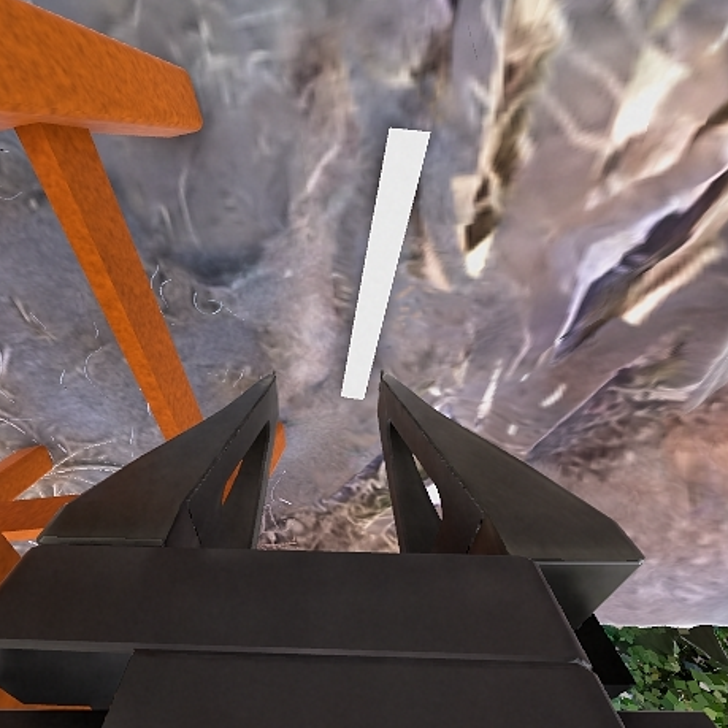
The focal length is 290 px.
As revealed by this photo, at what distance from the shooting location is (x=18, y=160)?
0.142m

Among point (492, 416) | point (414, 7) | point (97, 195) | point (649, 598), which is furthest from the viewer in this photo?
point (649, 598)

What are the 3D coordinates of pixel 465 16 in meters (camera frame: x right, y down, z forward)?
(0.050, -0.182, 0.131)

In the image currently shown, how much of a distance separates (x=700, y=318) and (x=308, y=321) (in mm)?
284

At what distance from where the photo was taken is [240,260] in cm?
19.5

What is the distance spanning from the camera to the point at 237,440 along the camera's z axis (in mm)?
67

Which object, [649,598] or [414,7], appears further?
[649,598]

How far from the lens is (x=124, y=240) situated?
0.116 meters

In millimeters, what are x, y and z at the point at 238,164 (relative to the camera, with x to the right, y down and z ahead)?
(-85, -135, 161)

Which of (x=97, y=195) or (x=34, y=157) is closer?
(x=34, y=157)

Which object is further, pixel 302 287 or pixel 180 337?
pixel 180 337

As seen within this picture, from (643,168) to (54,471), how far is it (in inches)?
22.62

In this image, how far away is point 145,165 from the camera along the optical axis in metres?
0.157

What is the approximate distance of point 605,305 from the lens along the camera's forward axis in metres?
0.246

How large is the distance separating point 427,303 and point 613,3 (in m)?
0.168

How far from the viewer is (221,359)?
261 millimetres

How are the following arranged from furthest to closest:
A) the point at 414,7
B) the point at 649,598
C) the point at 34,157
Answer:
the point at 649,598 > the point at 414,7 > the point at 34,157

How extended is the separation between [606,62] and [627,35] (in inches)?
0.43

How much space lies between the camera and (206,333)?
0.791ft

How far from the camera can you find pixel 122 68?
8.9 cm

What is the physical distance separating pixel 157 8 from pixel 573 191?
0.253m

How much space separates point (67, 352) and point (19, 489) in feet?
0.461

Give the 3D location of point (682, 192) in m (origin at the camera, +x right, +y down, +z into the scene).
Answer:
(0.172, -0.103, 0.181)
